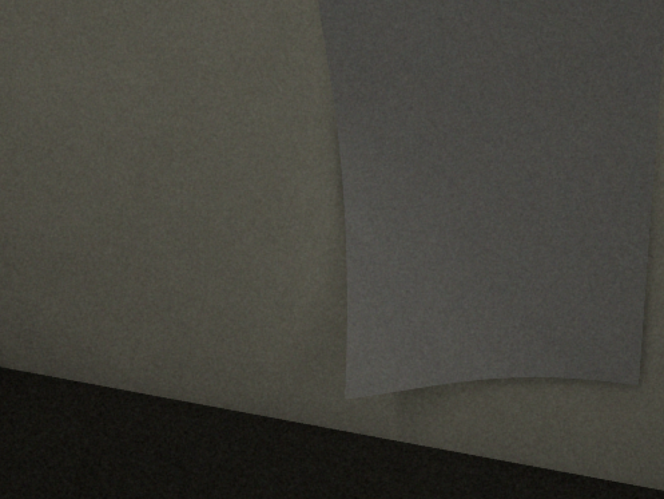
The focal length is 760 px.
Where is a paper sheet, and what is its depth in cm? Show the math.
Location: (521, 129)
Opposite edges: (343, 197), (653, 186)
Apparent span = √((653 − 343)² + (197 − 186)²) = 310 px
Real span ≈ 20.4 cm
Distance = focal length × real span / apparent span = 760 × 20.4 / 310 = 50.0 cm
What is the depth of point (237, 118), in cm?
55.6
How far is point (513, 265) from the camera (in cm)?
52.8
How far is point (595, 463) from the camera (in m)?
0.60
